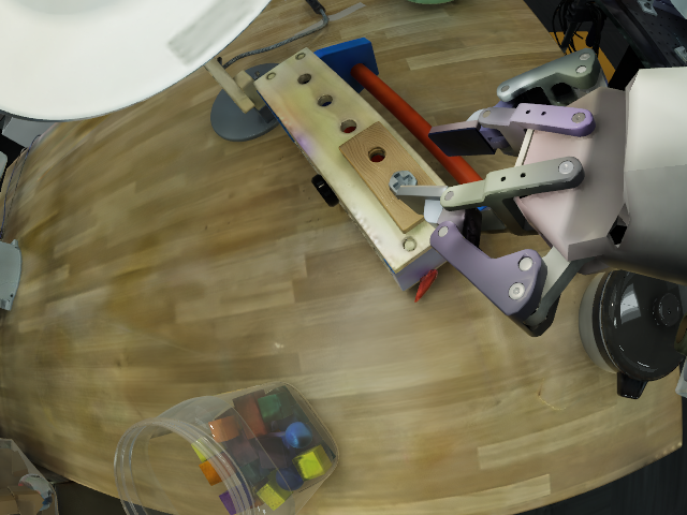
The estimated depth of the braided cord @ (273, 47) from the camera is 17.0 inches.
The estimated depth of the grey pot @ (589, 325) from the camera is 10.4 inches.
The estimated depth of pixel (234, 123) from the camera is 17.8 inches.
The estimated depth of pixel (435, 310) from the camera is 13.3 inches.
